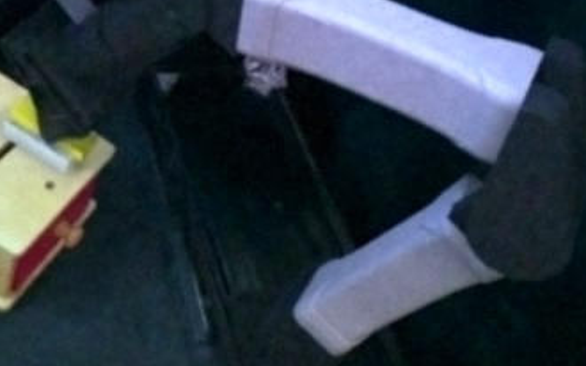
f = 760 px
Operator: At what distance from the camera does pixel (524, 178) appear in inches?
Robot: 17.2 inches.
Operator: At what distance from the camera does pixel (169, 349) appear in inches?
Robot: 29.9 inches.
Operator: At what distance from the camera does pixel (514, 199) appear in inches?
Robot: 17.7 inches.
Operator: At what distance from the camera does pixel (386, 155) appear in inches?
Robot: 35.9 inches.
